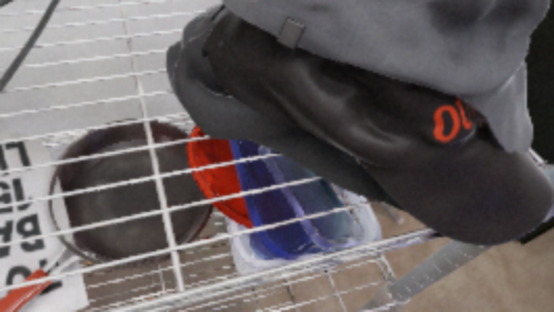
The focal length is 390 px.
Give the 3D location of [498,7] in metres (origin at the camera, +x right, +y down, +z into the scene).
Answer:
(0.126, -0.094, 0.258)

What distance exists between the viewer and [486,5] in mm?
244

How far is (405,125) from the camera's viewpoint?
0.289m

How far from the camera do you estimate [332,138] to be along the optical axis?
0.963 ft

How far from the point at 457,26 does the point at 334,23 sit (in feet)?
0.246

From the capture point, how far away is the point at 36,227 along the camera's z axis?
504 millimetres

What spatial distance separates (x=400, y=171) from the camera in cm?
30.2

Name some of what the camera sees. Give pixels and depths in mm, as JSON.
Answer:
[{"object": "dark gray baseball cap", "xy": [434, 5], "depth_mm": 246}]

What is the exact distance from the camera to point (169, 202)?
606 mm

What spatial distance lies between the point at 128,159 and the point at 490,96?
530 mm

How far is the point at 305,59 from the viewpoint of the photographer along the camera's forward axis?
0.278m

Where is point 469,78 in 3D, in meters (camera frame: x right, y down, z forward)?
(0.111, -0.053, 0.266)

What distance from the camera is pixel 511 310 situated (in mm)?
1431
